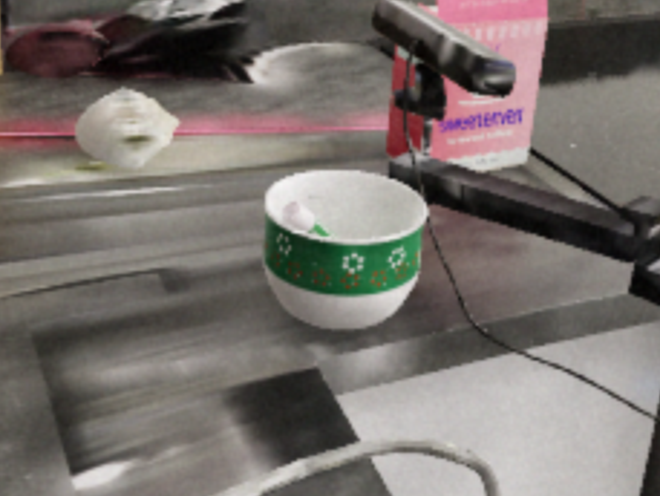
Quick one: the point at 281,62 or the point at 15,125, which is farther out from the camera? the point at 281,62
distance the point at 15,125 and the point at 327,111 0.32 m
What's the range from the camera to the point at 134,235? 1.06 m
Distance from camera to the point at 560,160: does it exceed 0.6 m? Return a boolean. true
quick q: the point at 399,122 under 0.5 m from the cam? Return a boolean. false
Tell me the distance between the camera and the point at 327,111. 1.34 m
